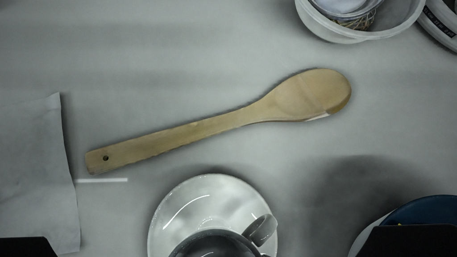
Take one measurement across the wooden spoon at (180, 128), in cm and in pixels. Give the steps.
True span ~ 30.1 cm
Endpoints: (85, 154), (350, 84)
Span in pixels = sqrt((350 - 85)**2 + (154 - 84)**2) = 274 px
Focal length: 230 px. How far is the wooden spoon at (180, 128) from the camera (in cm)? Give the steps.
Depth = focal length * true span / span in pixels = 230 * 30.1 / 274 = 25.3 cm
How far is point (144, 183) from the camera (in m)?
0.24
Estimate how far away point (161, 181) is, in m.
0.24
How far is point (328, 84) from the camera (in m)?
0.27
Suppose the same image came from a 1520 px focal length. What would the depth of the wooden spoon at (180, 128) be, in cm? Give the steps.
Depth = focal length * true span / span in pixels = 1520 * 30.1 / 274 = 167.0 cm
